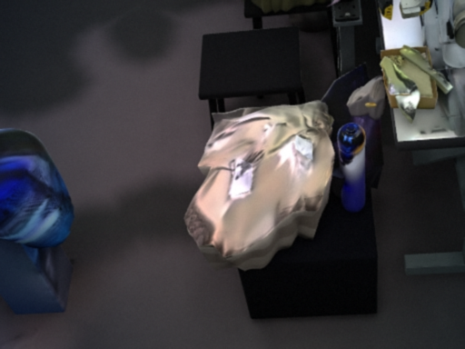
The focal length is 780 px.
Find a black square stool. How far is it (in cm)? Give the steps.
Position in the image: (241, 74)
Edges: (199, 84), (301, 74)
Size in pixels = √((301 - 199)² + (84 - 74)²) = 102 px
Physical size ≈ 33.9 cm
Depth = focal length · physical size / size in pixels = 780 · 33.9 / 102 = 259.2 cm
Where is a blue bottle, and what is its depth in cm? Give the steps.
Position in the image: (351, 163)
Edges: (339, 167), (364, 167)
Size in pixels = 364 - 339 = 25 px
Physical size ≈ 6.8 cm
Depth = focal length · physical size / size in pixels = 780 · 6.8 / 25 = 212.2 cm
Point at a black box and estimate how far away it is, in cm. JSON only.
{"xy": [328, 290], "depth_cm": 232.1}
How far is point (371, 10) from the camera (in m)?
3.296
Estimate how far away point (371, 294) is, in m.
2.332
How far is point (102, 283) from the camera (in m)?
2.649
